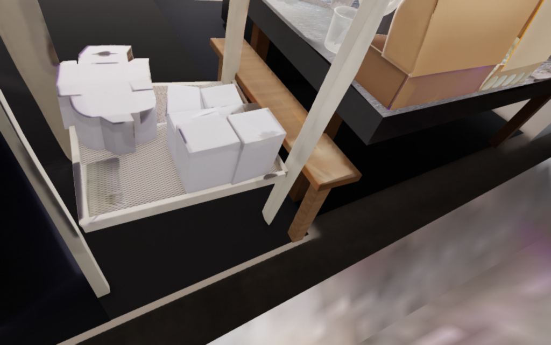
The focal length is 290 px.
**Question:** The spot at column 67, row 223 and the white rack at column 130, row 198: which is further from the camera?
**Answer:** the white rack at column 130, row 198

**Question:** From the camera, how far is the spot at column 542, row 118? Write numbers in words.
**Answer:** sixty inches

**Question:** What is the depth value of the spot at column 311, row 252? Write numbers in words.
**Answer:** twenty-eight inches

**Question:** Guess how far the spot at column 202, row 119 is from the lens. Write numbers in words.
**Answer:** twenty inches

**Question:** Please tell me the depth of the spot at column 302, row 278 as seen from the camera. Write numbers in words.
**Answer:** twenty-six inches

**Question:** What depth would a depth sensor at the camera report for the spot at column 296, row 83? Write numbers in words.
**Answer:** forty-eight inches

